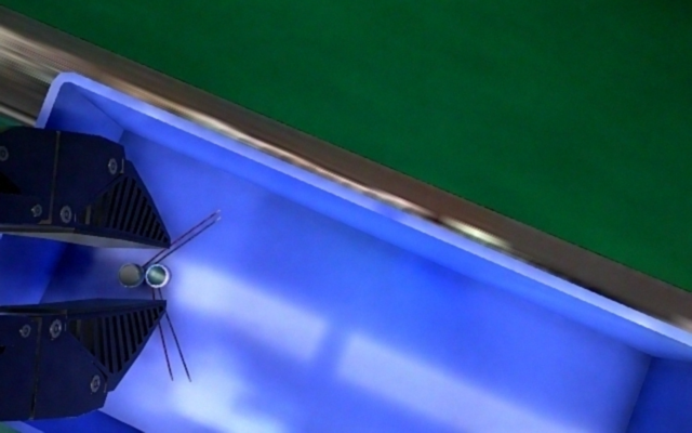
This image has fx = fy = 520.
Depth estimate for pixel column 142, row 338, please. Roughly is fine. Reply in plain English.
It's roughly 18 cm from the lens.
The microphone at column 157, row 276 is how far from pixel column 58, row 205? Roughly is fine. Reply in plain English.
I'd say 8 cm.
Which one is farther, camera-wise: pixel column 361, row 113 or pixel column 58, row 205? Reply in plain English.
I'd go with pixel column 361, row 113.
Tell me how far into the scene the microphone at column 157, row 276 sits, measured from the camera. Roughly is fine. Reply in plain English.
I'd say 21 cm.
In this picture, how far from the camera is pixel column 452, row 105? Roughly is fine. Reply in plain English.
Roughly 23 cm.
what is distance of pixel column 582, row 329 to the camera
Roughly is fine. Reply in plain English.
Pixel column 582, row 329 sits about 20 cm away.
What's the distance to pixel column 363, row 227 from the camera position? Roughly is fine. Reply in plain English.
20 cm.
